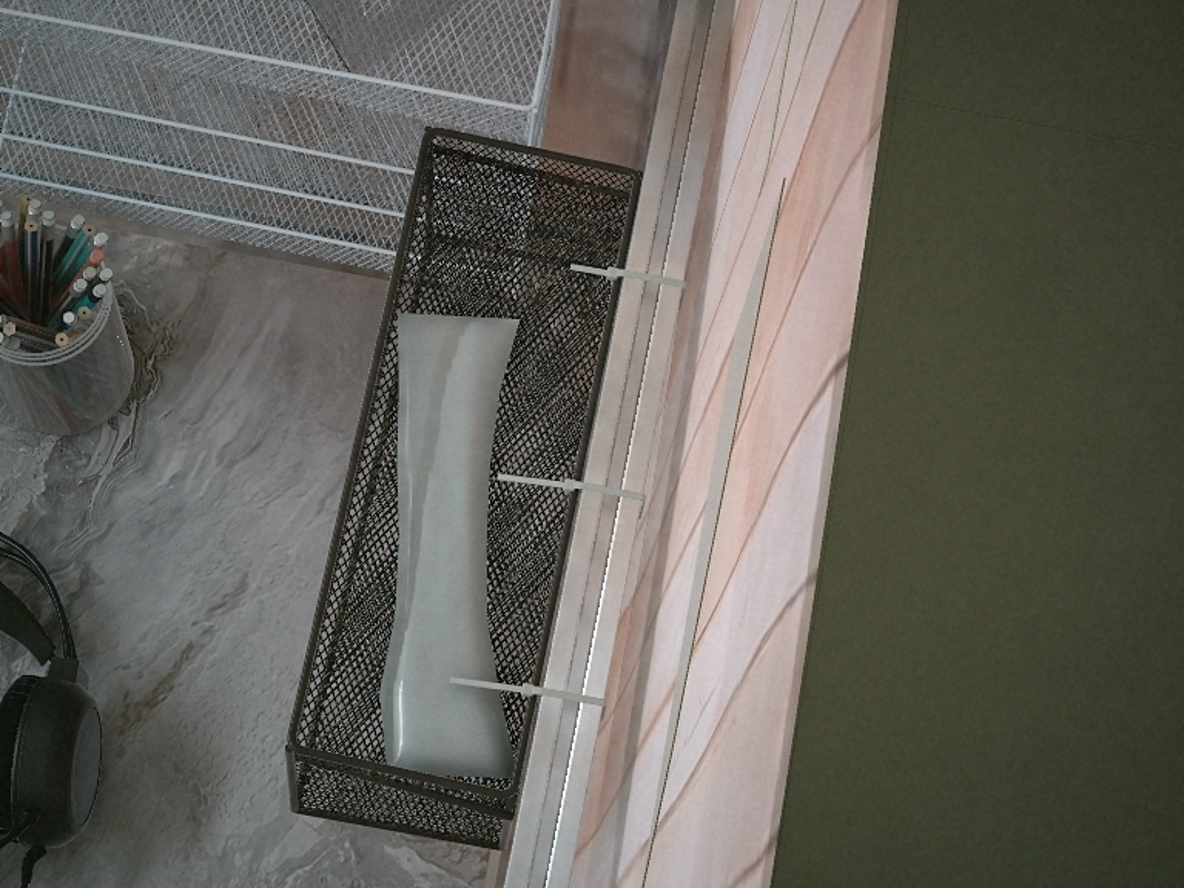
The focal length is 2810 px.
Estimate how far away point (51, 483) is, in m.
1.754
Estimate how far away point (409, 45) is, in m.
1.703
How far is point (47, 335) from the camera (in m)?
1.641
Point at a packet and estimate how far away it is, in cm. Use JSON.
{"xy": [460, 378], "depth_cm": 140.5}
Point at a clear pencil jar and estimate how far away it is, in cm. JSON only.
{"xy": [42, 387], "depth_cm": 167.3}
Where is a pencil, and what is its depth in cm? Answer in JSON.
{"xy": [45, 241], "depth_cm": 162.8}
